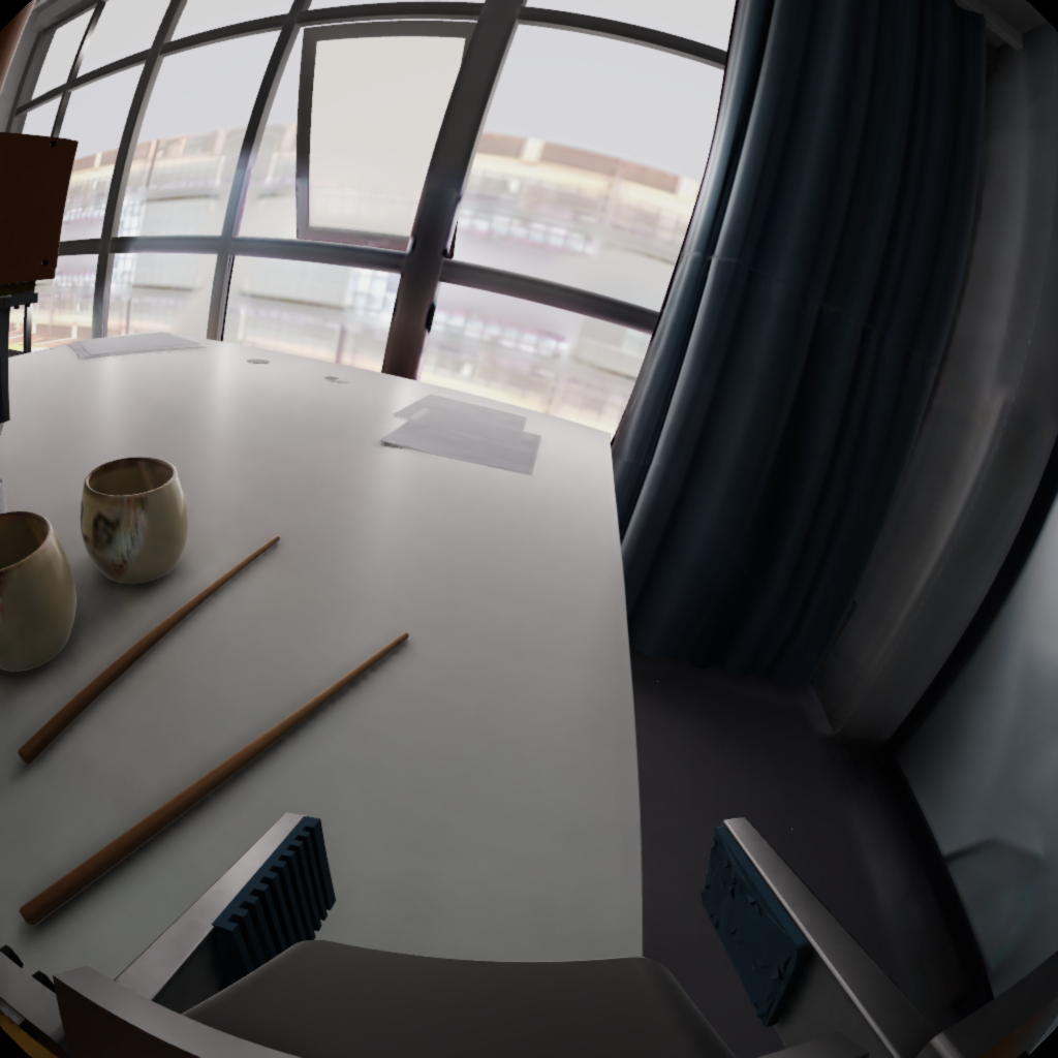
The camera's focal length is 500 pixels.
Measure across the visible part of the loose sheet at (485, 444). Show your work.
Actual size ~ 19.4 cm
Edge pixels: (399, 426), (536, 455)
Size in the image = sqrt((536 - 399)**2 + (455 - 426)**2) = 140 px
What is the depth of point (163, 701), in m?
0.186
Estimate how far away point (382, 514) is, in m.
0.421
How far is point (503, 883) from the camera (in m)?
0.163
